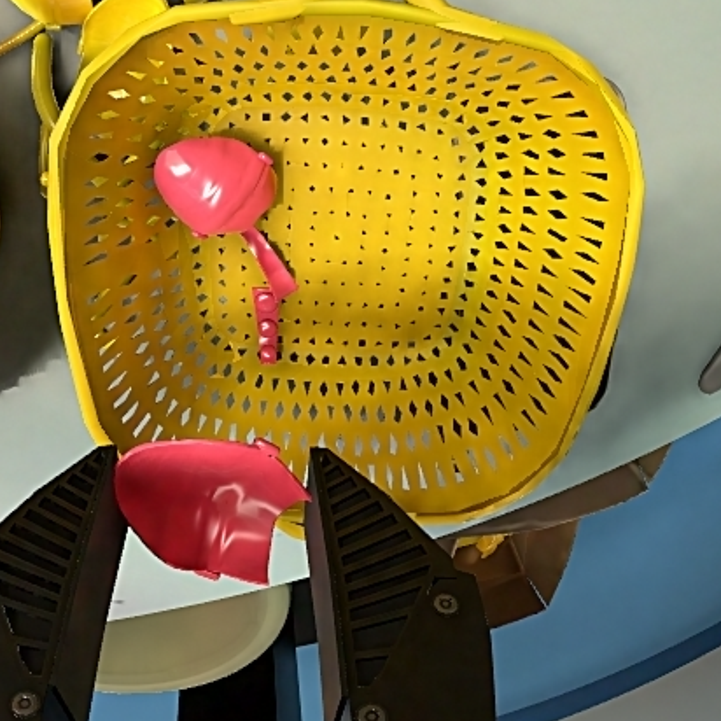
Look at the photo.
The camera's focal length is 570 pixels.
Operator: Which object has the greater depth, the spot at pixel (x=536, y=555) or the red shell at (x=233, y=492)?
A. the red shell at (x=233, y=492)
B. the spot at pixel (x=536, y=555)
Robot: B.
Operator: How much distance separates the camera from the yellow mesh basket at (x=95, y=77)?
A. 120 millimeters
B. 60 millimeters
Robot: A.
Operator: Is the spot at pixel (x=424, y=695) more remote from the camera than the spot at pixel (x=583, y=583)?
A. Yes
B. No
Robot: B.
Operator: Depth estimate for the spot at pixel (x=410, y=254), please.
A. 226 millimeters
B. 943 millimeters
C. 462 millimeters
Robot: A.
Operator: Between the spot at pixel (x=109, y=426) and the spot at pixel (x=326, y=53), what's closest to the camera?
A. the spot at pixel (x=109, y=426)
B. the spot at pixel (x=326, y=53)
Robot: B.
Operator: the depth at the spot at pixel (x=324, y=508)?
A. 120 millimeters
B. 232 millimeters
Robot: A.
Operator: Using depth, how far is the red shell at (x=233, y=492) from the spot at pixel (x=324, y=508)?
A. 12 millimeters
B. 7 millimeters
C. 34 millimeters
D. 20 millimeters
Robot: C.
